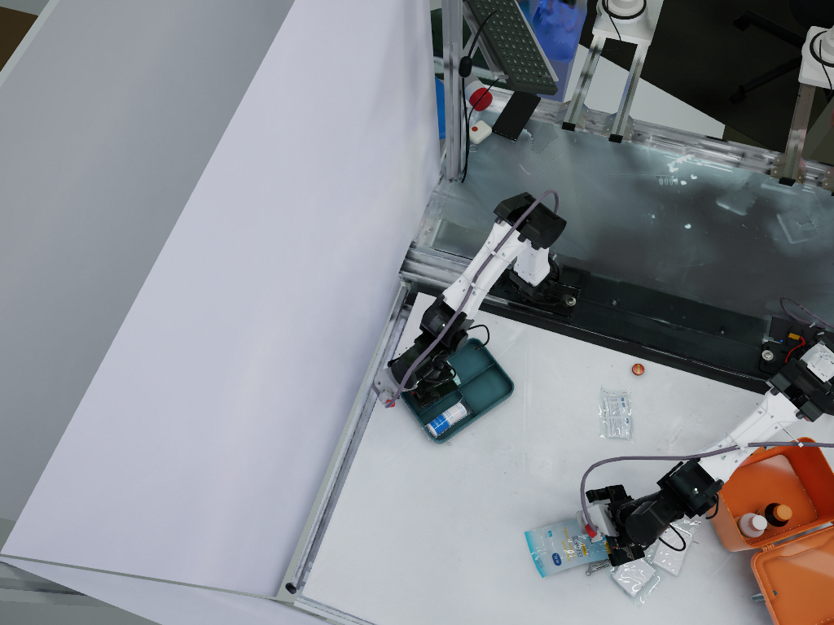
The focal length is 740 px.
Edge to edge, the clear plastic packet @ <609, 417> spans 0.2 feet.
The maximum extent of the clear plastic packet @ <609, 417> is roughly 0.4 feet.
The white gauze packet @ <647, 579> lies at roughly 4.7 feet from the camera.
